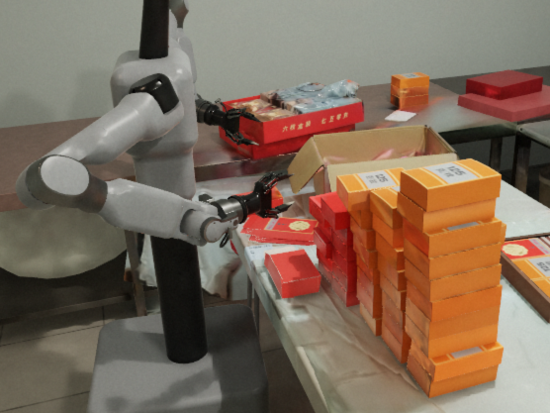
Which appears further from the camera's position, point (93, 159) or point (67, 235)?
point (67, 235)

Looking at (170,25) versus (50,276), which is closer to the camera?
(170,25)

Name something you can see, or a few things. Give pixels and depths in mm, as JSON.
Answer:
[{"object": "orange box", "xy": [441, 348], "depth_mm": 1241}]

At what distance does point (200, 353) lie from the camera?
78.20 inches

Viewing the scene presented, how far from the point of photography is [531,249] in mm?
1688

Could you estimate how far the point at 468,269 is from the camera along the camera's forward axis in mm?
1187

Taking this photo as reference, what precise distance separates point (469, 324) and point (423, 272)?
0.156 meters

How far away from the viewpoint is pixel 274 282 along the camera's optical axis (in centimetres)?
168.4

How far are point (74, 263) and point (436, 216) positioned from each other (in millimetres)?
1847

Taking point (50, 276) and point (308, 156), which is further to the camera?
point (50, 276)

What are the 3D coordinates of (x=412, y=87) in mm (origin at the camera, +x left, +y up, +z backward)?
(-653, 562, -2994)

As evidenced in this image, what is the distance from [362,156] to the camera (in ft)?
7.258

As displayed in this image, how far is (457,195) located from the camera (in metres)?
1.126

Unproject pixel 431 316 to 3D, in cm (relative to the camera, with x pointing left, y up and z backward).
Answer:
(-29.3, -20.5, -119.3)

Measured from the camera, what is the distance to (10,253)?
2.588m

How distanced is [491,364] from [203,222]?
674mm

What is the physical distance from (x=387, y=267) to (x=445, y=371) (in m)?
0.234

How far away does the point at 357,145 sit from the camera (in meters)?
2.191
